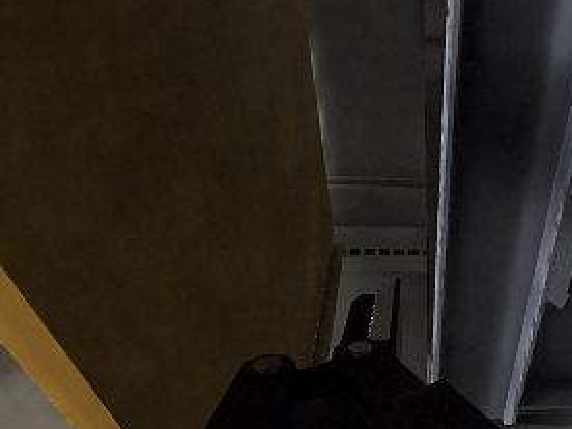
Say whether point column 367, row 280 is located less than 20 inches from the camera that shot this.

No.

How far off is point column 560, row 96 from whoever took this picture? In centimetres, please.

Approx. 16.1 centimetres.

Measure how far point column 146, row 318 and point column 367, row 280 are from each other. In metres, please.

Approx. 0.630 metres.

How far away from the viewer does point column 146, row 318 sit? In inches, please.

Approx. 12.5 inches.

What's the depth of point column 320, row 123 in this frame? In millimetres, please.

Approx. 864 millimetres.

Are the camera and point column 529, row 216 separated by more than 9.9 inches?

No.

